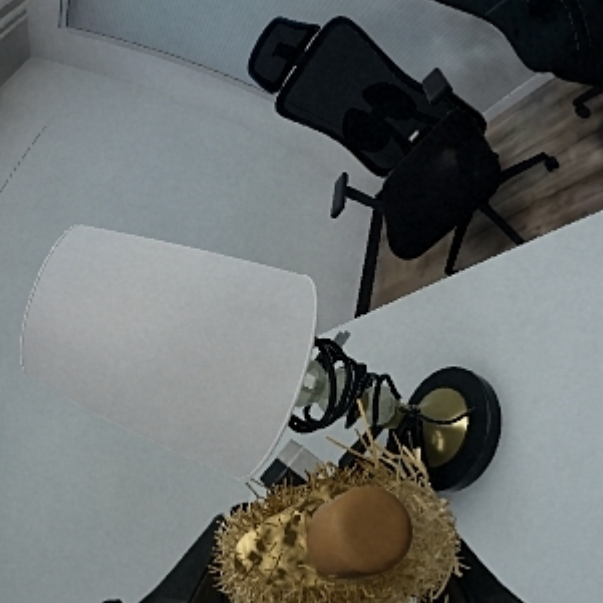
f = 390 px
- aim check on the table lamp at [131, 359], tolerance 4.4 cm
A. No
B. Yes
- A.
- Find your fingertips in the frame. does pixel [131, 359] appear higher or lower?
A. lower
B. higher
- B.
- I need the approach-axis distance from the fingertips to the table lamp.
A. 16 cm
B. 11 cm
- B.
